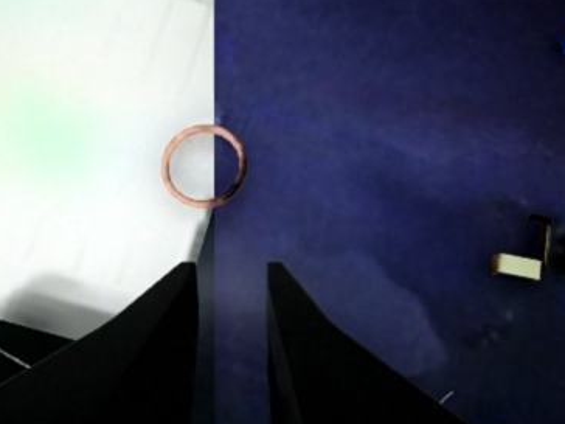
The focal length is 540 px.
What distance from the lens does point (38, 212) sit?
0.484 ft

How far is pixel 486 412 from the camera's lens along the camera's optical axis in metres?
0.140

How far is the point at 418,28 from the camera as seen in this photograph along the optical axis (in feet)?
0.540

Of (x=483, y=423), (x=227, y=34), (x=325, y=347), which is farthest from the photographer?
(x=227, y=34)

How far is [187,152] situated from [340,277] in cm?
5.5

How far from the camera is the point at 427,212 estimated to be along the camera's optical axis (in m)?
0.152

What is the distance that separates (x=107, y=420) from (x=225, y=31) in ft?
0.436

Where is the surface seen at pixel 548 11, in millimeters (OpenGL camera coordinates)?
(80, 60, -168)

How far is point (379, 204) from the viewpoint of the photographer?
0.497ft

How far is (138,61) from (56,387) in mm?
124

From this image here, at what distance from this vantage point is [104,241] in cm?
14.6

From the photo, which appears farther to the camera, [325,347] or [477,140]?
[477,140]

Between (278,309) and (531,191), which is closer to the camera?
(278,309)

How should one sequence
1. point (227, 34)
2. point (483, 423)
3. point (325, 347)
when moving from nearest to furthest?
point (325, 347) → point (483, 423) → point (227, 34)

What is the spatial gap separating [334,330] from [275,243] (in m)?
0.079

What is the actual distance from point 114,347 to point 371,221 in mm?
99

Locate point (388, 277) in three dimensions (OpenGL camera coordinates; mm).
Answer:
(28, -17, -147)

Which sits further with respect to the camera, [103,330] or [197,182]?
[197,182]

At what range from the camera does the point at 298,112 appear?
6.17 inches

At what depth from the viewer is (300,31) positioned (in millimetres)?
163

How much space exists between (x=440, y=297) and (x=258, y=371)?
5.2cm

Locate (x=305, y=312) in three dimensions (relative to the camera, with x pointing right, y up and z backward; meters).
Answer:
(0.003, -0.014, -0.076)

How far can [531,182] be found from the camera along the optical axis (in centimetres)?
15.5
